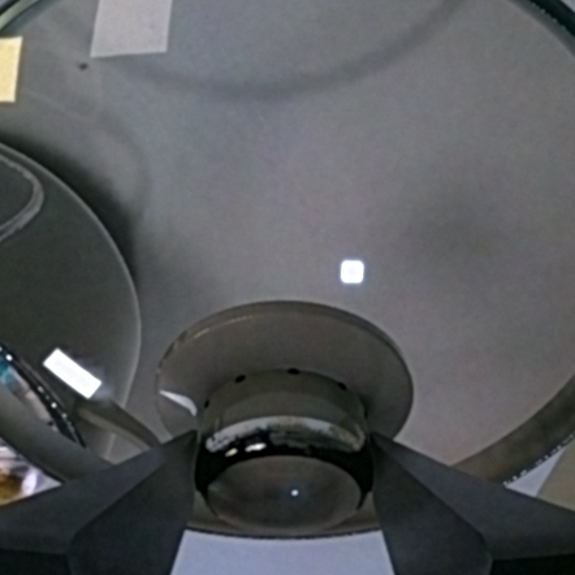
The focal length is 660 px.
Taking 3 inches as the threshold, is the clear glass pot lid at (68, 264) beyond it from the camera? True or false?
True.
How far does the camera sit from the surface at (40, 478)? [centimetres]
Around 37.7 centimetres.
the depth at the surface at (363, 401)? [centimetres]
Around 16.5 centimetres.
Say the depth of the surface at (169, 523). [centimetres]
Around 13.4 centimetres.
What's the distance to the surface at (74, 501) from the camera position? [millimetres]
Around 103 millimetres.
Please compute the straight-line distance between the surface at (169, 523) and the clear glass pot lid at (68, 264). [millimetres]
Around 65 millimetres.
